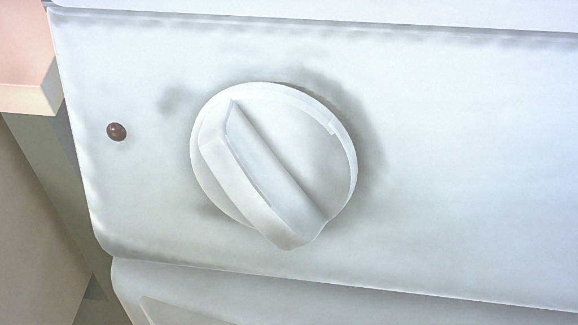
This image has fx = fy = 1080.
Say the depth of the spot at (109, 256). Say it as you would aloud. Eighteen inches.
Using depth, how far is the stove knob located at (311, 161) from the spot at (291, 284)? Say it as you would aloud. Three inches.
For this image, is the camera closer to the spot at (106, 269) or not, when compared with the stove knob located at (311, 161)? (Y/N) N.
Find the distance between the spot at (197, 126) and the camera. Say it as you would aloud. Thirteen inches.
